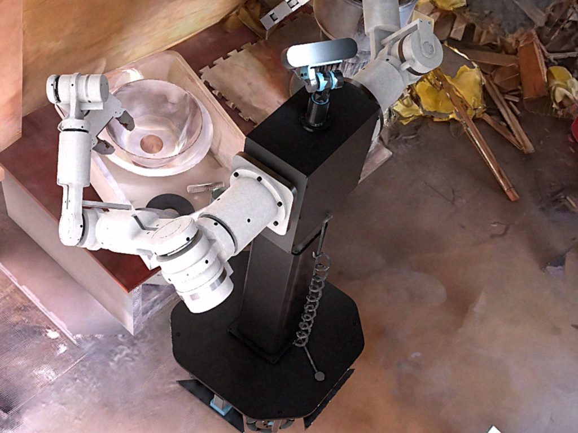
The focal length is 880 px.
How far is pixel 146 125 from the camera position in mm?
2706

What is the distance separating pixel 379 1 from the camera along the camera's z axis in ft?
7.44

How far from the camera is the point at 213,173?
2.71 metres

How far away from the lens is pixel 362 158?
208.2 cm

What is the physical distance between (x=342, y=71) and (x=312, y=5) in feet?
1.89

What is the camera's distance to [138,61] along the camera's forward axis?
105.65 inches

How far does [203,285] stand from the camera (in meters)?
1.74

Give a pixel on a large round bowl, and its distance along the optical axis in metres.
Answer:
(154,101), 2.676 metres

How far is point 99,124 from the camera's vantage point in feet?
7.50

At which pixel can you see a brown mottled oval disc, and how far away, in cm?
(153, 141), 268.6 cm

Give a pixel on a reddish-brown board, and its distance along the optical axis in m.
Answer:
[528,93], 3.759 m

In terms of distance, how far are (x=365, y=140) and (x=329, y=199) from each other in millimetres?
161

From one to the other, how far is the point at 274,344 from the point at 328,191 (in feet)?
2.22

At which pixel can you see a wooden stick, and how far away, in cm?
(476, 135), 351.2 cm

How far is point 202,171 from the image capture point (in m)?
2.70

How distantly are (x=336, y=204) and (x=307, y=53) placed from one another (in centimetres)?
46.5

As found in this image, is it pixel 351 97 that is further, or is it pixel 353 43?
pixel 351 97

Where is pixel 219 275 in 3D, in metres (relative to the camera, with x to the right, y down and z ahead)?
(-0.138, 0.118, 1.756)

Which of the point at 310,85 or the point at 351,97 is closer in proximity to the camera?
the point at 310,85

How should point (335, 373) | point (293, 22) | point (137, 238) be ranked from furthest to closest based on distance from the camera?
1. point (293, 22)
2. point (335, 373)
3. point (137, 238)

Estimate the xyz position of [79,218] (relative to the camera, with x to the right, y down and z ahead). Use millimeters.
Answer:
(-468, 4, 1970)

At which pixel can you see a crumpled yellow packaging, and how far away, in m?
(463, 84), 3.696 m
